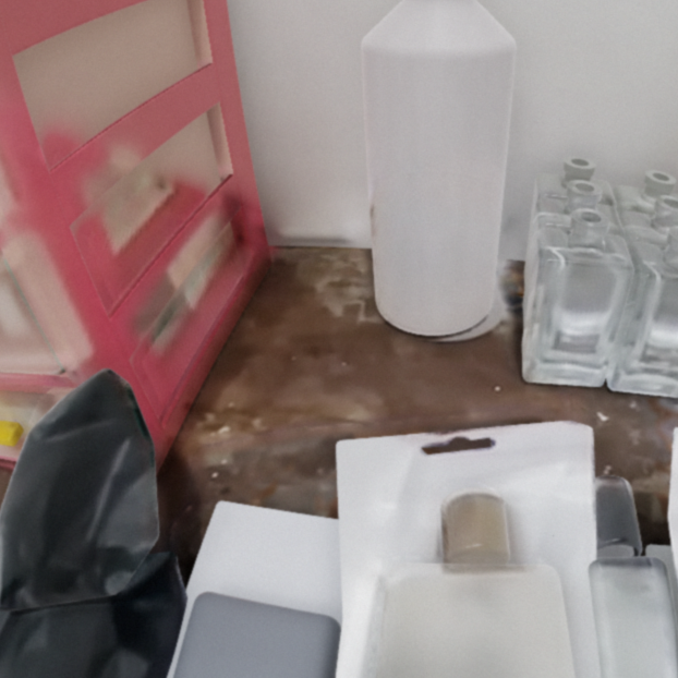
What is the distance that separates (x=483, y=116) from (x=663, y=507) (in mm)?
157

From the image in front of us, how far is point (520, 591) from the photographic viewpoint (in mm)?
116

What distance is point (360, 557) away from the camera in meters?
0.144

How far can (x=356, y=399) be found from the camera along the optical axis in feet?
0.753

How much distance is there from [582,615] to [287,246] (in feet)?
0.865

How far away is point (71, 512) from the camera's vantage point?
13.7 centimetres

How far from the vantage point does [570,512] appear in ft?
0.456

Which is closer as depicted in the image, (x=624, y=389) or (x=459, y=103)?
(x=459, y=103)

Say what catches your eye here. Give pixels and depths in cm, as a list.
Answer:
- white plastic bottle (419,237): 21.9 cm
- black pouch (79,605): 12.9 cm

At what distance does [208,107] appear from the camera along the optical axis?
0.743 ft

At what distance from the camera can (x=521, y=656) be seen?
104mm

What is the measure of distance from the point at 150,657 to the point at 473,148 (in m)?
0.199

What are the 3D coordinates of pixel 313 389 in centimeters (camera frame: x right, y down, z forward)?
(-1.1, 2.1, 23.7)

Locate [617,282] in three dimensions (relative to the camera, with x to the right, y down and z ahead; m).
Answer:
(0.099, -0.024, 0.184)

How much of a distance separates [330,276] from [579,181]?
0.140 m

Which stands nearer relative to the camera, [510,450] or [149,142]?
[510,450]

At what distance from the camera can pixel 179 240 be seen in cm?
21.9

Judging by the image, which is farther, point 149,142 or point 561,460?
point 149,142
